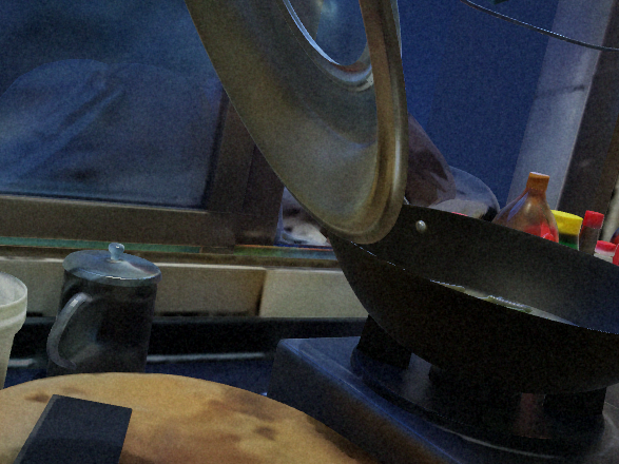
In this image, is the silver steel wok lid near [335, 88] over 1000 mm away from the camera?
no

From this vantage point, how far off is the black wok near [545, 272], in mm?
987 mm

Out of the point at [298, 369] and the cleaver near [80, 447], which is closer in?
the cleaver near [80, 447]

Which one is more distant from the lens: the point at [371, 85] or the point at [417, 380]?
the point at [417, 380]

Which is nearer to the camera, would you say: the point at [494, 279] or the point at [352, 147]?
the point at [352, 147]

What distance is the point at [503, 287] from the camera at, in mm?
987 mm

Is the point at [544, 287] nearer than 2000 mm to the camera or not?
yes

